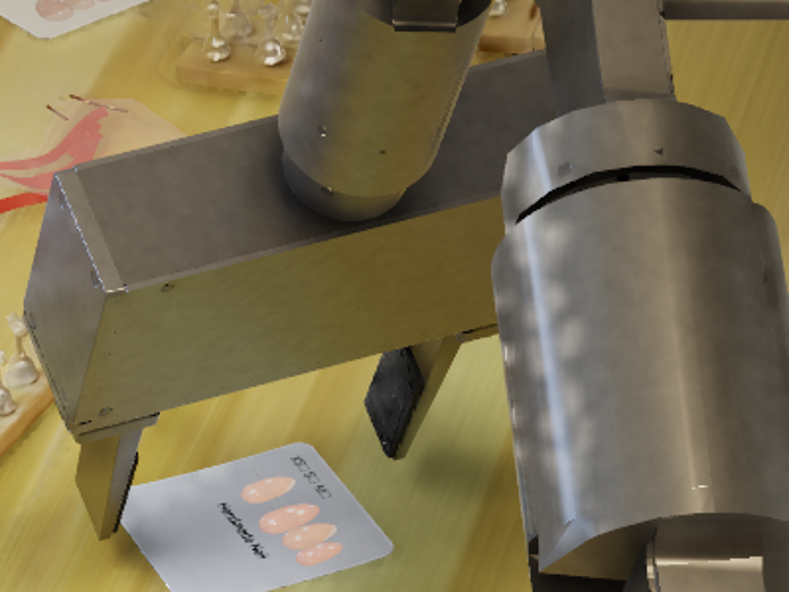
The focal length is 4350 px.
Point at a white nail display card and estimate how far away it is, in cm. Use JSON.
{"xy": [247, 547], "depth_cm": 140.4}
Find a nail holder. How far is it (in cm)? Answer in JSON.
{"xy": [6, 405], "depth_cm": 146.5}
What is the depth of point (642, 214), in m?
1.046
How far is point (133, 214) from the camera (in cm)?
123.8
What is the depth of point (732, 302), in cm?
103.8
